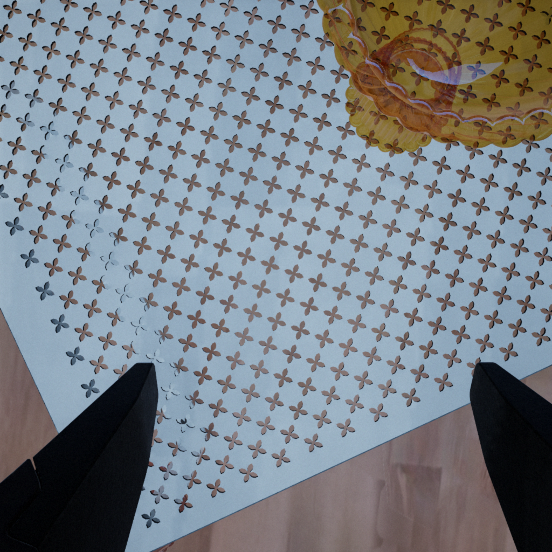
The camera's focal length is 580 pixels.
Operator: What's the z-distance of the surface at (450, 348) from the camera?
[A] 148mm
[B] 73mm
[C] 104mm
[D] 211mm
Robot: [D]
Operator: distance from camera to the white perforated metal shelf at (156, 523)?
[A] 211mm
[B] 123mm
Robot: [A]
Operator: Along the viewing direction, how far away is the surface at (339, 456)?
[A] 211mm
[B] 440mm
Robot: [A]
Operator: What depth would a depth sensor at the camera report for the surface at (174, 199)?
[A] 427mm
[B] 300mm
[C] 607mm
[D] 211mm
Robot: [D]
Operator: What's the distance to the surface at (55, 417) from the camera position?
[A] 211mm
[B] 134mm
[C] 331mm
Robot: [A]
